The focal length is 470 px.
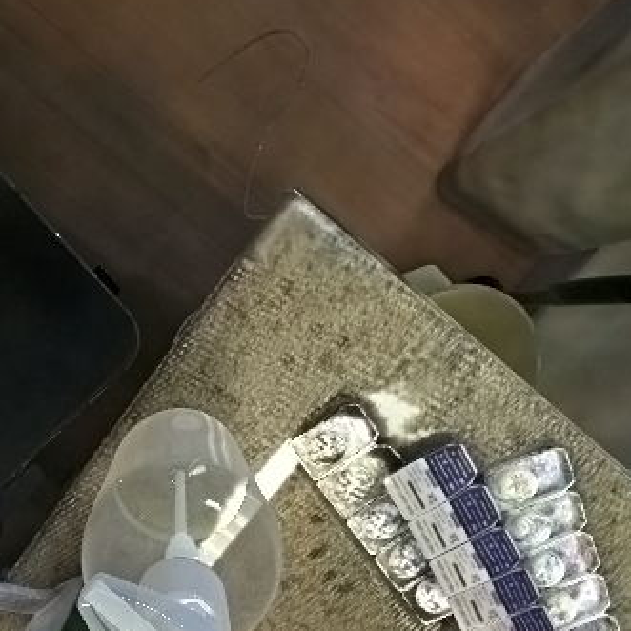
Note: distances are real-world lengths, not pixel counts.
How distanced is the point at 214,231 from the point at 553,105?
1.996 ft

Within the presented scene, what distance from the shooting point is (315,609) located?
262 mm

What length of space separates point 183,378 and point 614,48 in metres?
0.882

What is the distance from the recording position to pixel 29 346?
22.9 centimetres

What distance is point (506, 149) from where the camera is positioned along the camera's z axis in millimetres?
1056

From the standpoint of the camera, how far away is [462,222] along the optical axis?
1.304m

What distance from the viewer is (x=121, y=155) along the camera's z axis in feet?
3.565

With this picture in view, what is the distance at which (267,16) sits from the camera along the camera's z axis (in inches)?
47.10

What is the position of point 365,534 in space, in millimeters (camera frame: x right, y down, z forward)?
(26, 134, 270)

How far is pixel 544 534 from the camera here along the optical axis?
29.4cm

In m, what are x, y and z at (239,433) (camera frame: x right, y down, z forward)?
(-0.046, 0.071, 0.255)

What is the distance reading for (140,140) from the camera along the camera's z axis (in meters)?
1.101

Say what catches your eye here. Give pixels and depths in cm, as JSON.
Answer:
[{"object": "translucent pump bottle", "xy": [208, 504], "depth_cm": 13.0}, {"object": "black rod", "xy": [586, 290], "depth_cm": 94.1}]
